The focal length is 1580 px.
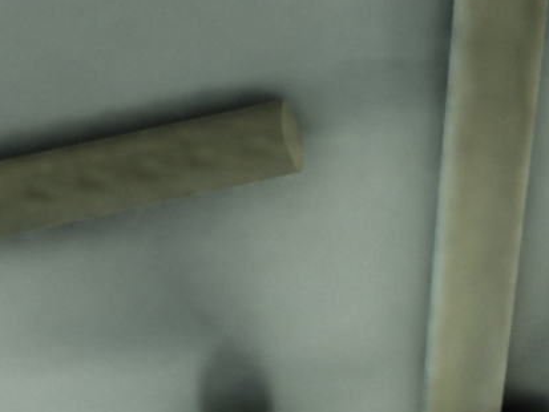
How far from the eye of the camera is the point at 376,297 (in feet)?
0.408

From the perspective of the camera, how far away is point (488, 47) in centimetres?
10.0

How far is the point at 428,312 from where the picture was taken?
0.126 metres

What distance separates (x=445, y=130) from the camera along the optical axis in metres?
0.107

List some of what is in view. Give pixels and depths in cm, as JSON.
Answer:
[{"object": "wooden chopstick", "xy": [497, 43], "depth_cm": 9.9}]

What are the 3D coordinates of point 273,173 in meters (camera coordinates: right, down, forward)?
(0.000, -0.002, 0.109)

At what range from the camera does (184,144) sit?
0.355ft

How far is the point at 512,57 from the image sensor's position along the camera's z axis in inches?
3.95

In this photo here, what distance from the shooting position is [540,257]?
120 millimetres

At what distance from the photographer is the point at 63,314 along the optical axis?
12.8 centimetres
